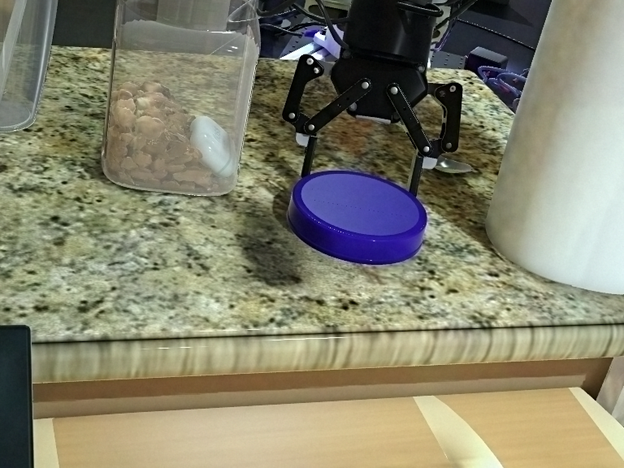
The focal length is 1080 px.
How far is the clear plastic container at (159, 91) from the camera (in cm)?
83.8
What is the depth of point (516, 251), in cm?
88.3
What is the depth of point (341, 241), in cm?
83.8
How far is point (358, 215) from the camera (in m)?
0.864
